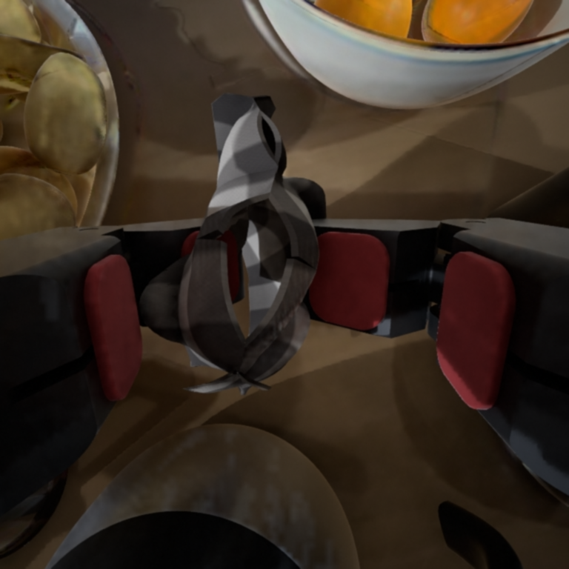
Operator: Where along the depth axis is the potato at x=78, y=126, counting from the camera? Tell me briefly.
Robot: Roughly 7 inches from the viewpoint.
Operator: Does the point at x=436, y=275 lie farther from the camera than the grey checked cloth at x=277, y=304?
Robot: Yes.
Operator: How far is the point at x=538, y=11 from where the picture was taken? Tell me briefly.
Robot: It's 9 inches away.
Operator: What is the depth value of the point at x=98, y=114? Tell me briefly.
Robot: Maybe 7 inches.
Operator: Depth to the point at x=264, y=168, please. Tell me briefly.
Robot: I'd say 4 inches.
